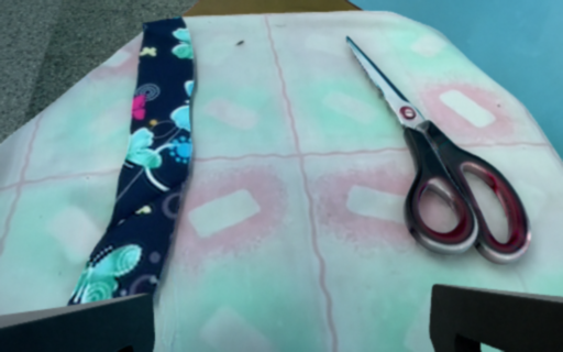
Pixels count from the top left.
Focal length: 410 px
### Taking depth into account, what's the distance between the scissors at (x=440, y=167) and the navy blue floral ribbon at (x=155, y=164) in metres? Digits only.
0.175

### Estimate the distance from the camera to point (x=167, y=240). Use metres. Digits only.
0.221

### What distance separates point (x=167, y=240) from point (x=235, y=219) in metres? Digits only.
0.039

### Camera distance of the scissors at (x=440, y=167) in metres? Digits only.
0.248

### What depth does the camera see the navy blue floral ribbon at (x=155, y=164) at in metres? Digits only.
0.250

### Is point (x=201, y=208) nearer to the point the photo was taken from than point (x=112, y=46)?
Yes.

### How much farther from the viewer is point (x=19, y=79) than point (x=235, y=219) in metres? Digits only.
1.271

